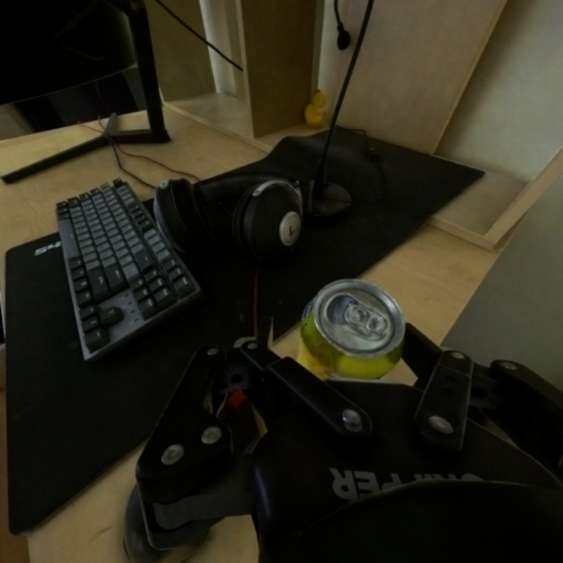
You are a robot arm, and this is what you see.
Checking: how far is the black gooseneck microphone @ 319,207 from my camera right now? Answer in a sentence.
In this image, the depth of the black gooseneck microphone @ 319,207 is roughly 377 mm.
distance camera the black cable @ 169,10
Answer in a sentence.
The black cable @ 169,10 sits 478 mm from the camera.
Could you estimate how much farther the small yellow duck @ 319,98 is from the camera than the inline cord switch @ 370,154? Answer in a sentence.
Along the optical axis, the small yellow duck @ 319,98 is offset behind the inline cord switch @ 370,154 by 114 mm.
What is the distance between the camera and pixel 208,520? Answer in a sentence.
The depth of pixel 208,520 is 62 mm.
Find the distance between the small yellow duck @ 319,98 and the inline cord switch @ 370,154. Answer in a sentence.
A straight line from the small yellow duck @ 319,98 to the inline cord switch @ 370,154 would be 269 mm long.
Compare pixel 530,390 with the black headphones @ 178,211: which one is closer to the camera? Answer in a sentence.
Comparing pixel 530,390 with the black headphones @ 178,211, the nearer to the camera is pixel 530,390.
What's the depth to pixel 385,8? Answer in a sentence.
Relative to the camera, pixel 385,8 sits at a depth of 447 mm.
